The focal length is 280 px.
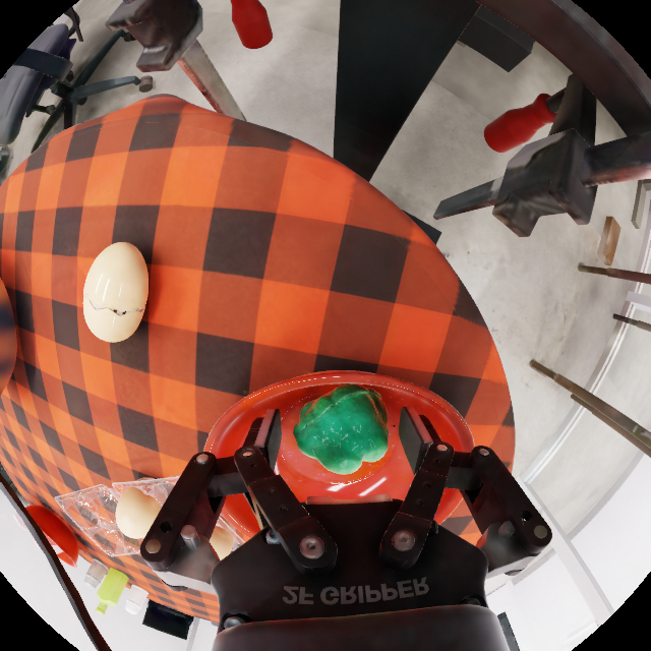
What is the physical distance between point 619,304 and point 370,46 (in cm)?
172.1

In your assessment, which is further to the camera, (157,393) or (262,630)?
(157,393)

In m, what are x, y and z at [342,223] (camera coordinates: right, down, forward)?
(0.010, -0.060, 0.156)

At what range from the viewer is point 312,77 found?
2.315 ft

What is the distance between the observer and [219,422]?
0.126m

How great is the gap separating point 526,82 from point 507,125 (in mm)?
1290

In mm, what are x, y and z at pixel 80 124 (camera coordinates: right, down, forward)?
(-206, -169, 127)

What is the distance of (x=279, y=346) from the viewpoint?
176mm

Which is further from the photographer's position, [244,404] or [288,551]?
[244,404]

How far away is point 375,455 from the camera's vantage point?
135 millimetres

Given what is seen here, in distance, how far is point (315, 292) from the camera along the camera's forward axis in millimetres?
167

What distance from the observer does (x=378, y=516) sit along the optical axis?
0.079m

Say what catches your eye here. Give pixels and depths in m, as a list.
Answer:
- egg [122,271]: 0.127 m
- green broccoli [355,435]: 0.132 m

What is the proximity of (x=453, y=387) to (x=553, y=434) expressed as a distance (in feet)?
5.092

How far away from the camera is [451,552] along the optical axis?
0.060 m

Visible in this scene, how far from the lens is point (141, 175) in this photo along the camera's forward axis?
145mm

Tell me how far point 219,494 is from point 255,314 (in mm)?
106

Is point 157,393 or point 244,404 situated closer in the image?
point 244,404
